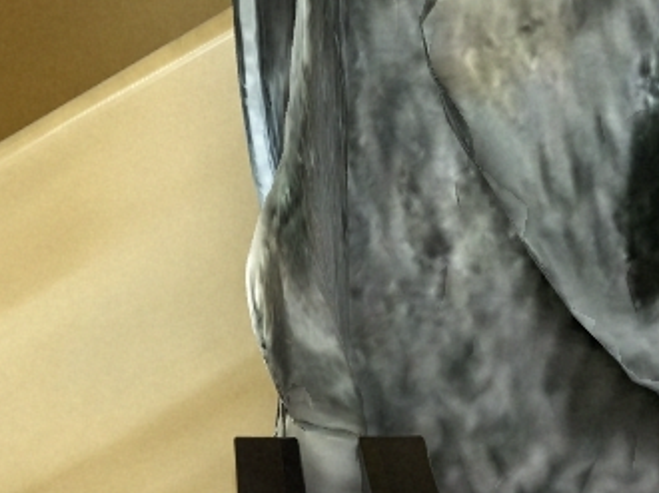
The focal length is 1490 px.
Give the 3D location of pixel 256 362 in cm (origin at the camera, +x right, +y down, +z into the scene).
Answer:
(-1.2, 1.9, 24.1)

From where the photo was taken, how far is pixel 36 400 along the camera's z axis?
0.794ft

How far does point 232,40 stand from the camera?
24.7 cm

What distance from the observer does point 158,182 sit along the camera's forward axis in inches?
9.66

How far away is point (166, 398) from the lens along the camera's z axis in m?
0.24

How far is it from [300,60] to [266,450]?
54 mm

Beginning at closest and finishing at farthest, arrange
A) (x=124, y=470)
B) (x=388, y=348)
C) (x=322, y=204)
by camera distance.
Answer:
(x=322, y=204), (x=388, y=348), (x=124, y=470)

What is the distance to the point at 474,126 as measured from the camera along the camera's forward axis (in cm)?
22.1

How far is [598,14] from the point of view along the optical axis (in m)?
0.23

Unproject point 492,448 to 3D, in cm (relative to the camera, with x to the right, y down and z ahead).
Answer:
(2.4, 2.9, 21.9)

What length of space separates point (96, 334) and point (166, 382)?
14 millimetres

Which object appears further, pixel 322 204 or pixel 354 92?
pixel 354 92

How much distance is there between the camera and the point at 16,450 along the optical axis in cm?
24.1

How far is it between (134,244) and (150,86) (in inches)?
1.04

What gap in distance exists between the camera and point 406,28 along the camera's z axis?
0.22m

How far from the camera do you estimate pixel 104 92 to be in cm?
24.8

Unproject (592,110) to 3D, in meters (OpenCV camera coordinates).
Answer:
(0.039, -0.020, 0.228)

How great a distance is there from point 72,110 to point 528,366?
8.7 centimetres

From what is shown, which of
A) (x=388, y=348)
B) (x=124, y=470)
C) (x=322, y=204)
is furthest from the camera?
(x=124, y=470)

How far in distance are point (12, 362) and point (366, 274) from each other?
0.215 ft

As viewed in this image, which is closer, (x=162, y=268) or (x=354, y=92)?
(x=354, y=92)

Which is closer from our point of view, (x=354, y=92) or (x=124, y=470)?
(x=354, y=92)
